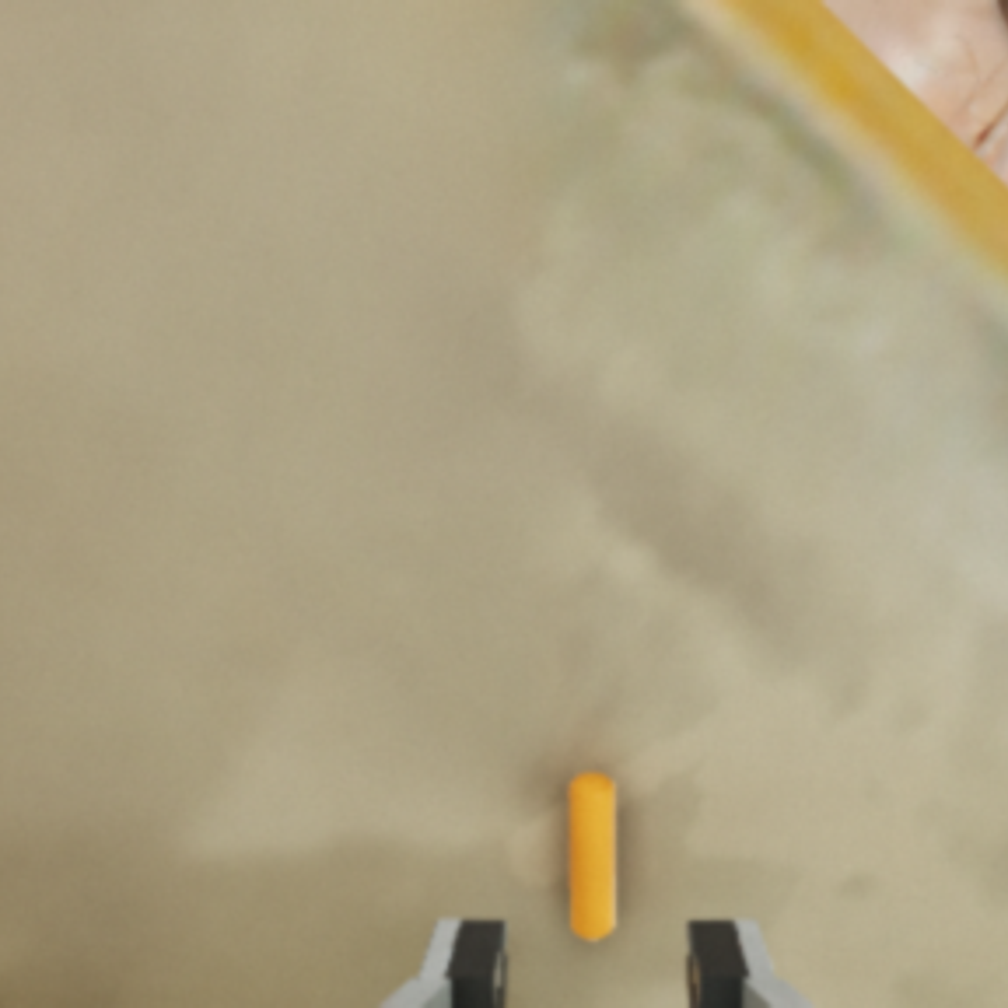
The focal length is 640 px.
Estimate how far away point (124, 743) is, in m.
0.181
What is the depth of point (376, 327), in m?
0.171
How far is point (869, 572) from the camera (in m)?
0.180
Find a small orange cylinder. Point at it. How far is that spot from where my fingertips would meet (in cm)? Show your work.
Where the fingertips would meet: at (597, 941), depth ≈ 14.0 cm
Small orange cylinder: at (596, 918), depth ≈ 17.5 cm
Forward = object depth - fingertip depth = 17.5 - 14.0 = 3.5 cm
Right of the fingertips ≈ 0.0 cm
Down from the fingertips ≈ 1.8 cm
Distance = √(forward² + right² + down²) = √(3.5² + 0.0² + 1.8²) = 3.9 cm
